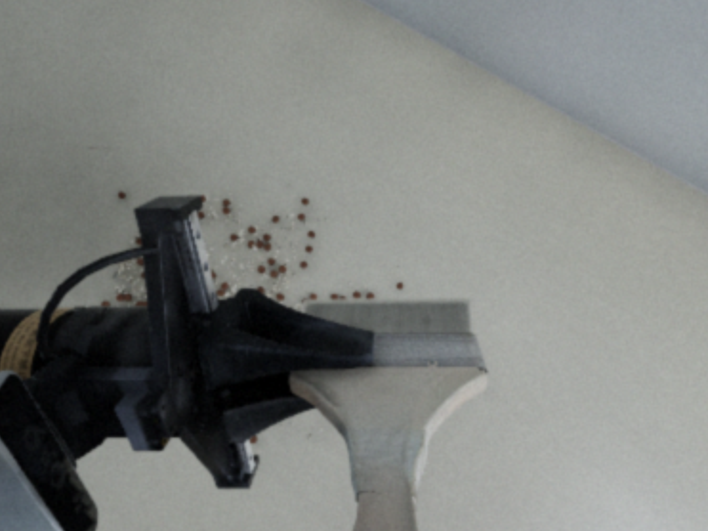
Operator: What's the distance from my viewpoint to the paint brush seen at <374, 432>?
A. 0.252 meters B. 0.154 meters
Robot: B
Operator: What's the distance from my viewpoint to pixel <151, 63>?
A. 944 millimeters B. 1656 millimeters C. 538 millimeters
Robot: C
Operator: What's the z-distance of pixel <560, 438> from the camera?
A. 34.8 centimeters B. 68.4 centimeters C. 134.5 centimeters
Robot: A
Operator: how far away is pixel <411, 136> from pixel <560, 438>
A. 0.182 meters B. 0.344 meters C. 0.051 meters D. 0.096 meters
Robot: B
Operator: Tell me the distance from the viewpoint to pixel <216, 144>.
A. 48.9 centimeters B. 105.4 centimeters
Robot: A
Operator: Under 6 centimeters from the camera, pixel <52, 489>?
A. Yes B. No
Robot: B
